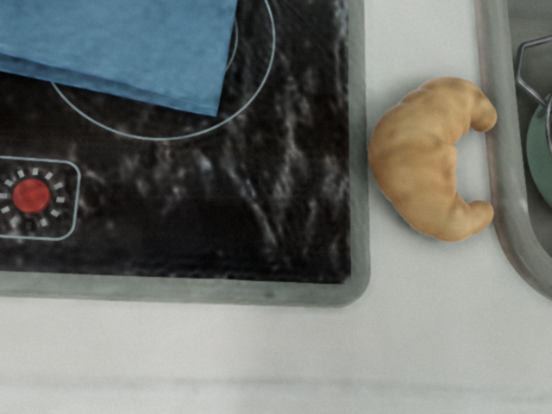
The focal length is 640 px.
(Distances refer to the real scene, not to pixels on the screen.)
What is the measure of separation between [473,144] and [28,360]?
18.4cm

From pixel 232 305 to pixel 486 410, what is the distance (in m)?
0.098

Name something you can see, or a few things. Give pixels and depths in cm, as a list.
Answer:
- croissant (418, 119): 23.4 cm

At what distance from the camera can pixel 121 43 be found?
0.774 ft

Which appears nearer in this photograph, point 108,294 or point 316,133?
point 108,294

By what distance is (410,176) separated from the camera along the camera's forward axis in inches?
8.94

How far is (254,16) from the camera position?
0.840ft

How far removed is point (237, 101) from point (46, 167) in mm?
74

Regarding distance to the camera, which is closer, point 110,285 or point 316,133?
point 110,285

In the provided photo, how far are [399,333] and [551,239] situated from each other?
0.437 feet

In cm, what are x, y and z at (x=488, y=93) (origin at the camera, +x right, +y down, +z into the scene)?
(8.7, -4.6, 26.2)

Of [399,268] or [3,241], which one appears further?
[399,268]

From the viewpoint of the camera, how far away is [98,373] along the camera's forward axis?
213 mm

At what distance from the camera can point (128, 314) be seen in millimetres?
220

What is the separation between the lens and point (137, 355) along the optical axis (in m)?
0.217

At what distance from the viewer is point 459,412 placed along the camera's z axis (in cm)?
22.7

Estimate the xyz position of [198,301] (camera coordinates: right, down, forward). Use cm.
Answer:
(-2.7, 3.3, 22.2)

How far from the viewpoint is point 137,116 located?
0.237 metres
